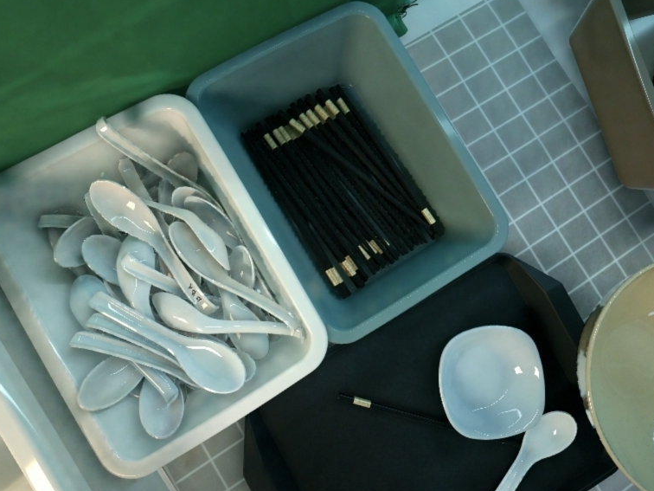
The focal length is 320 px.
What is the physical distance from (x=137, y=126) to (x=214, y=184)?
0.09 metres

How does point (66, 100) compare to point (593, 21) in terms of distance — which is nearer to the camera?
point (66, 100)

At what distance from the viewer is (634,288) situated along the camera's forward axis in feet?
1.06

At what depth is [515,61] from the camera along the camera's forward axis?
1.477 ft

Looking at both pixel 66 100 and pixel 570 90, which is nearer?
pixel 66 100

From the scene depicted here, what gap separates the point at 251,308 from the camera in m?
0.36

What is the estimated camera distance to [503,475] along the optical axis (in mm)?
398

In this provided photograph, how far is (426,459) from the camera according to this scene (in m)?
0.39

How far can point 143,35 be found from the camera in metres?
0.25

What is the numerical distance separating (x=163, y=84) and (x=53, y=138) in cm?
10.9

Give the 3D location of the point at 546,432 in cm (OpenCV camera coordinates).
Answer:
(26.9, 22.9, 39.5)

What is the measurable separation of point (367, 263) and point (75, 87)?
32.2 cm

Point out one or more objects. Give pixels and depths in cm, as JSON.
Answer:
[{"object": "white spoon", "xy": [557, 425], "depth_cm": 38.8}, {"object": "small white bowl", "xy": [504, 373], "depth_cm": 40.3}, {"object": "chopstick", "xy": [324, 225], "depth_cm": 39.8}]

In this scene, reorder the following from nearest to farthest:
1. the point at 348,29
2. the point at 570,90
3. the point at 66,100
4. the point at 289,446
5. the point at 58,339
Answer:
the point at 66,100, the point at 58,339, the point at 348,29, the point at 289,446, the point at 570,90

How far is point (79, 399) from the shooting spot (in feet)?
0.92

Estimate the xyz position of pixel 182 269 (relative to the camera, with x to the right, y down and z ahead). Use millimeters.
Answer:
(-142, 24, 317)

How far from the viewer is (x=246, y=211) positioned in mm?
310

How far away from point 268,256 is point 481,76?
0.39 metres
